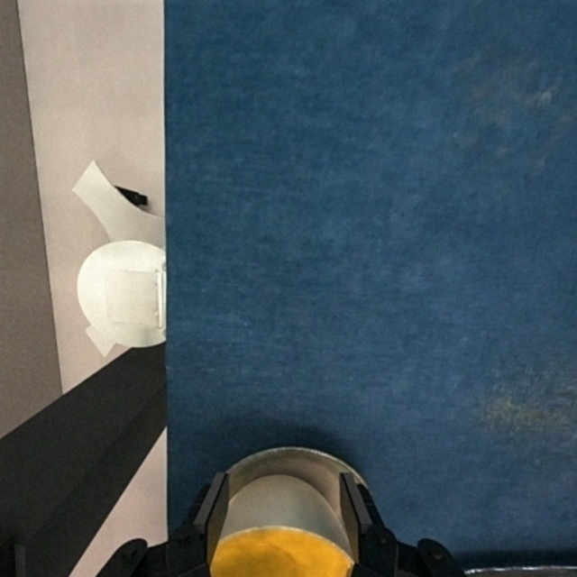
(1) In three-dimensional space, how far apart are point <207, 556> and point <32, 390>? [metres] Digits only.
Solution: 1.42
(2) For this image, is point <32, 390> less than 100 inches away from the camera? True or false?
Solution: true
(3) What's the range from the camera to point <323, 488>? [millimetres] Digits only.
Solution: 217
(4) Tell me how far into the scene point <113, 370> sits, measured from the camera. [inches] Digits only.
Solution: 20
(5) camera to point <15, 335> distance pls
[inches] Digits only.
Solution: 38
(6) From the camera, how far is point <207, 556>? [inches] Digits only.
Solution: 4
